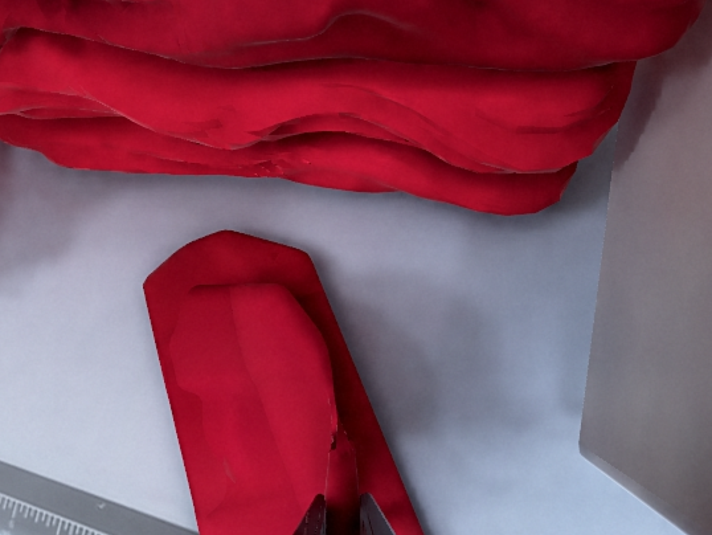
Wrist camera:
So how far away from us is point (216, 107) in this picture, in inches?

Depth: 4.2 in.

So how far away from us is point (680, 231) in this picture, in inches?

Depth: 3.1 in.

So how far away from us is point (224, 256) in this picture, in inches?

Depth: 5.5 in.

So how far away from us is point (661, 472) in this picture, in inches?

Depth: 2.8 in.

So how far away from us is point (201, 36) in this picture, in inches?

Depth: 3.5 in.

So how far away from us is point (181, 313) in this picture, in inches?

Depth: 5.4 in.

